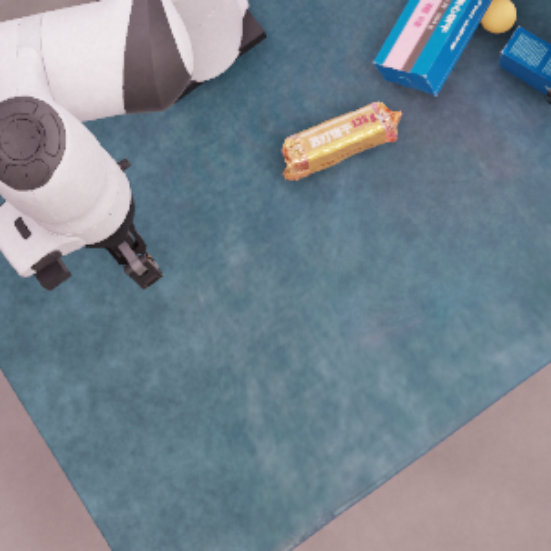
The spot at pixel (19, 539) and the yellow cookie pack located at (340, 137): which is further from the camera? the spot at pixel (19, 539)
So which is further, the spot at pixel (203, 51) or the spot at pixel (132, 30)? the spot at pixel (203, 51)
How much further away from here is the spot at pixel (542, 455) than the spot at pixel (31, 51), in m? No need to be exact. approximately 1.2 metres
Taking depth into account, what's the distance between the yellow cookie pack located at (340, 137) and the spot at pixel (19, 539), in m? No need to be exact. approximately 1.2 metres
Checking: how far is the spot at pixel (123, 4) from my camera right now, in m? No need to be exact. approximately 0.7 metres
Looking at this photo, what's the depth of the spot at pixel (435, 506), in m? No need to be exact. approximately 2.0 metres
